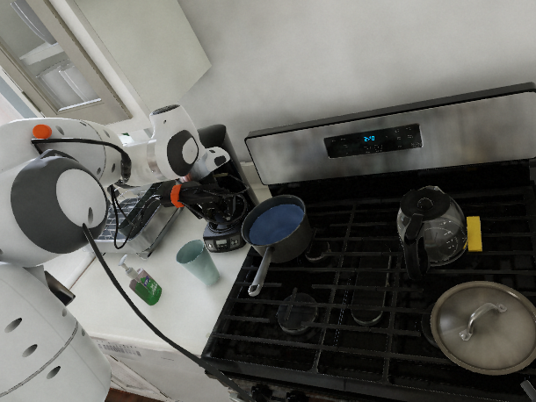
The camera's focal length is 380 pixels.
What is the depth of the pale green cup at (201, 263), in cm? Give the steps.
Actual span ≈ 14.3 cm
Edge pixels: (183, 245), (217, 279)
Apparent span = √((217 - 183)² + (279 - 245)²) = 48 px
Distance = focal length × actual span / apparent span = 380 × 14.3 / 48 = 113.2 cm
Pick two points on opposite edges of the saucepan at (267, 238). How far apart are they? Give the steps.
Actual span ≈ 17.9 cm
Edge pixels: (246, 216), (288, 260)
Apparent span = √((288 - 246)² + (260 - 216)²) = 61 px
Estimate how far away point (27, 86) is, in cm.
97.5
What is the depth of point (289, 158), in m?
1.12
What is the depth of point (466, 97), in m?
0.88
